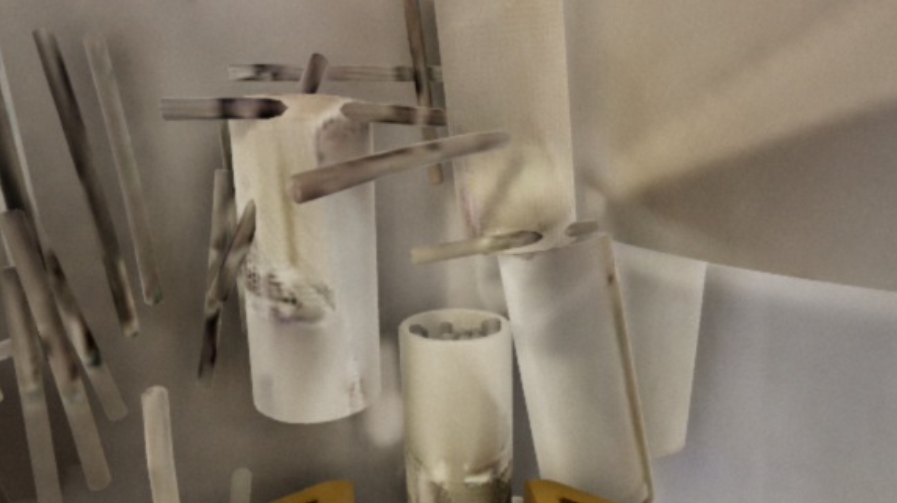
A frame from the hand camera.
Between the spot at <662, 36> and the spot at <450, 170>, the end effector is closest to the spot at <450, 170>.
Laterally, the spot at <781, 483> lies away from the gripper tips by 7 cm right.
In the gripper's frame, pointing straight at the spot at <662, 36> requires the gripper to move up.
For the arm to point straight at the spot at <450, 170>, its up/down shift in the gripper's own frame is 6 cm up.
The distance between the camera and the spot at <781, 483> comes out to 9 cm.
